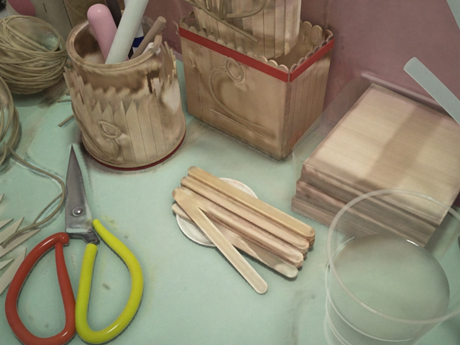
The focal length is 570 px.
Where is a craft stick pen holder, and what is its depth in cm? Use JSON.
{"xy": [148, 116], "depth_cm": 48.2}
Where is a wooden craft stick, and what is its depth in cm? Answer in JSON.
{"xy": [243, 247], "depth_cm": 46.5}
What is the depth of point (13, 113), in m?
0.525
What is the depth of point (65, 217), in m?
0.481
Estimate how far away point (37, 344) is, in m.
0.411
